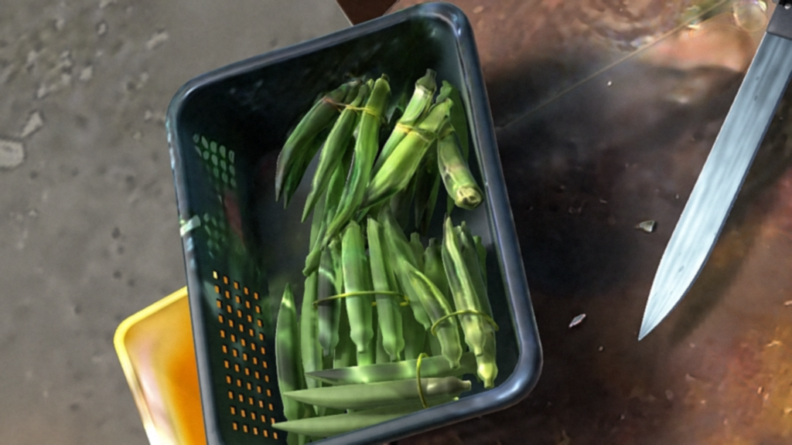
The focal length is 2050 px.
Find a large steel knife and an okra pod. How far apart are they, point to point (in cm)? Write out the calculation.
Large steel knife: at (667, 290), depth ≈ 153.7 cm
Okra pod: at (457, 172), depth ≈ 158.6 cm
Difference across the image ≈ 18.0 cm
Depth difference = 158.6 - 153.7 = 4.9 cm
Straight-line distance = √(difference across the image² + depth difference²) = √(18.0² + 4.9²) = 18.7 cm
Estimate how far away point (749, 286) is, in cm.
153.9
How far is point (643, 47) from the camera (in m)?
1.65
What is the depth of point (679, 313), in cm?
154.9
